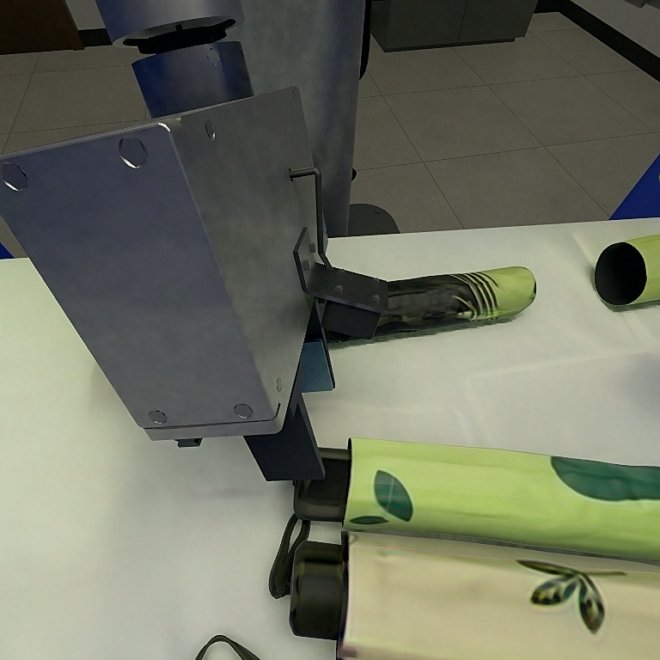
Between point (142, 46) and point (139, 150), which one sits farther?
point (142, 46)

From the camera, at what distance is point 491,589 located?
0.19 metres

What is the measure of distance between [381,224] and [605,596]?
2.609 ft

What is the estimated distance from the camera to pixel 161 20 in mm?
106

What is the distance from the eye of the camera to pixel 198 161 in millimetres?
80

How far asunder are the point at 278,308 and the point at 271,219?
29 millimetres

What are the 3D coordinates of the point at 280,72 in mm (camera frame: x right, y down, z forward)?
(-40, -207, 313)

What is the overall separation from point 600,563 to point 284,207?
250mm

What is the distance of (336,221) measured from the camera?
474 millimetres

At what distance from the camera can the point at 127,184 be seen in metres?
0.08

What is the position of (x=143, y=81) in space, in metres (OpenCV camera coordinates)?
(-0.057, -0.077, 0.120)

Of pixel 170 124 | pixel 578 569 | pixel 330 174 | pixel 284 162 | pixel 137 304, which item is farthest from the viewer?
pixel 330 174

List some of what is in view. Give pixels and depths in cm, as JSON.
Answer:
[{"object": "folded umbrella", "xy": [430, 309], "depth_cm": 31.0}, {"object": "light green cylinder", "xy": [576, 510], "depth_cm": 21.5}]

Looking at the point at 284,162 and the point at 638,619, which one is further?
the point at 638,619

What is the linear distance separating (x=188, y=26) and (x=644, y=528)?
12.36 inches

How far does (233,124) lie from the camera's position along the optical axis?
4.00 inches

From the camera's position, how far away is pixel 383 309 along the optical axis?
6.27 inches

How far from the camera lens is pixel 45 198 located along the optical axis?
0.261 ft
